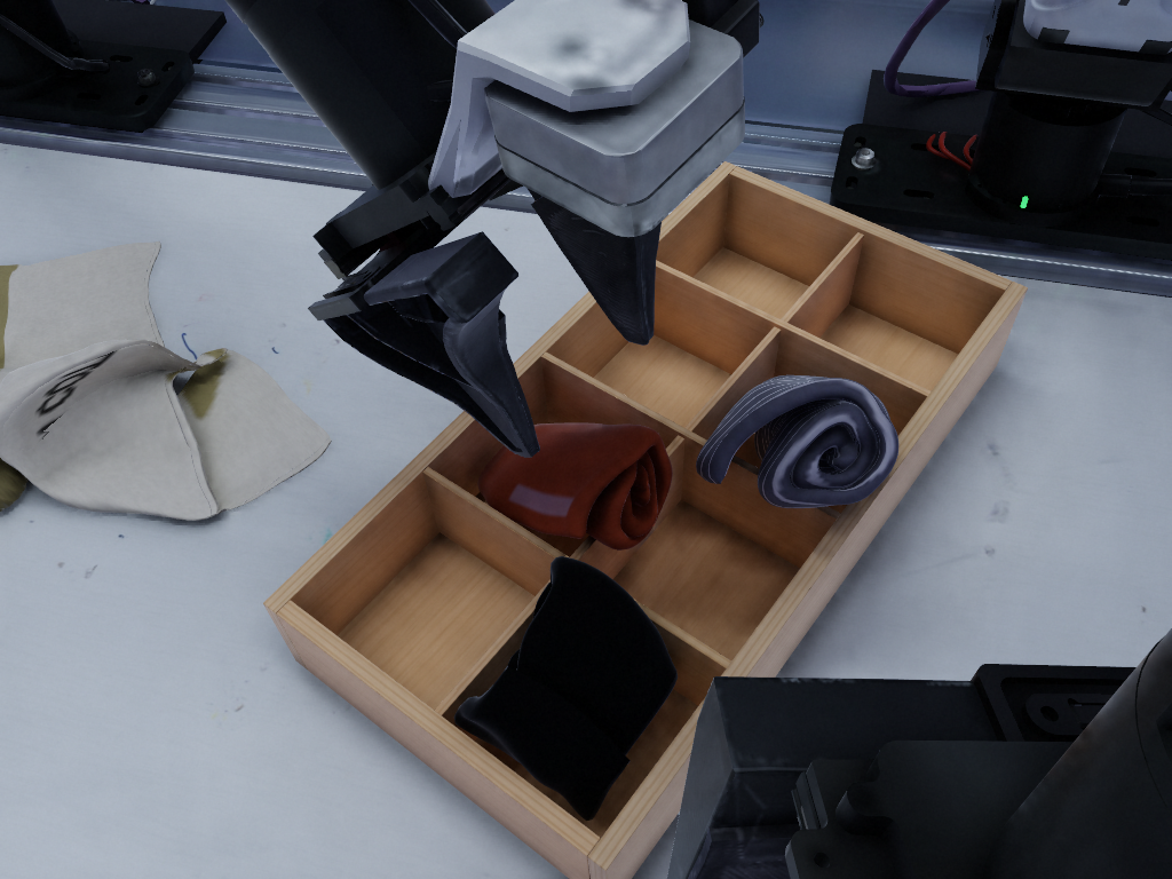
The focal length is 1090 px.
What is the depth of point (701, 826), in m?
0.202
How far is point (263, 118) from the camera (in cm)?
68.0
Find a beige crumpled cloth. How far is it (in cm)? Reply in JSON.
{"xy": [78, 396], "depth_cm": 49.3}
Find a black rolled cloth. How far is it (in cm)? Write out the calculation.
Location: (585, 713)
Edge pixels: (523, 766), (632, 597)
Size in pixels = √((632 - 523)² + (766 - 597)²) = 201 px
Physical size ≈ 6.7 cm
Depth = focal length × physical size / size in pixels = 1090 × 6.7 / 201 = 36.3 cm
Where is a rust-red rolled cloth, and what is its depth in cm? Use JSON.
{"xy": [622, 503], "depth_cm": 38.7}
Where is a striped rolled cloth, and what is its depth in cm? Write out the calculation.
Location: (800, 418)
Edge pixels: (706, 441), (898, 441)
Size in pixels = 898 - 706 = 192 px
Physical size ≈ 6.8 cm
Depth = focal length × physical size / size in pixels = 1090 × 6.8 / 192 = 38.6 cm
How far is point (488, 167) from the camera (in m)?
0.260
